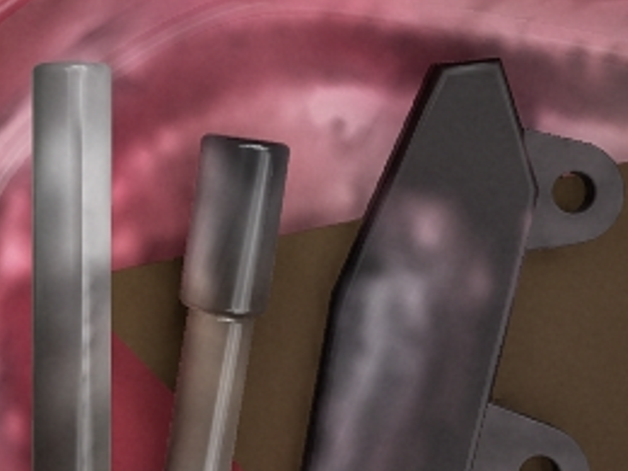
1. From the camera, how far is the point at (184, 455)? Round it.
14 centimeters
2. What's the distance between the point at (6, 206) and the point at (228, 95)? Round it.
3 centimeters
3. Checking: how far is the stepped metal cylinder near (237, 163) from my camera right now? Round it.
14 centimeters
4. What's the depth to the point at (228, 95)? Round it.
15 centimeters
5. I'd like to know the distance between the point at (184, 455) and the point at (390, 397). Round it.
3 centimeters
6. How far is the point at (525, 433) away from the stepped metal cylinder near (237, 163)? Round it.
5 centimeters
